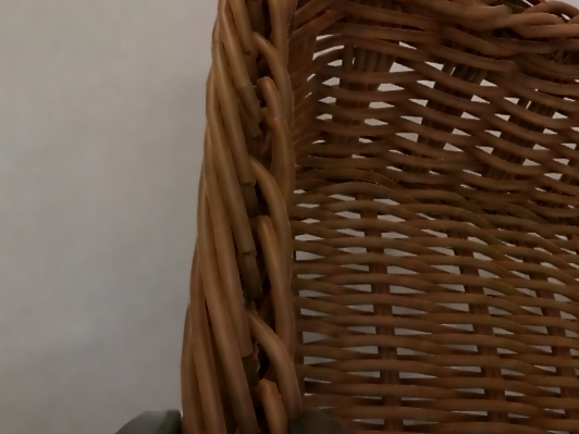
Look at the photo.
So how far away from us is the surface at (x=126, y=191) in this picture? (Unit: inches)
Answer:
Estimated at 8.1 inches.
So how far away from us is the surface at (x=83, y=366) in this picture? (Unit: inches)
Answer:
Estimated at 6.9 inches.
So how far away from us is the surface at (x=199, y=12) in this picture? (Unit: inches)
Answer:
Estimated at 10.0 inches.
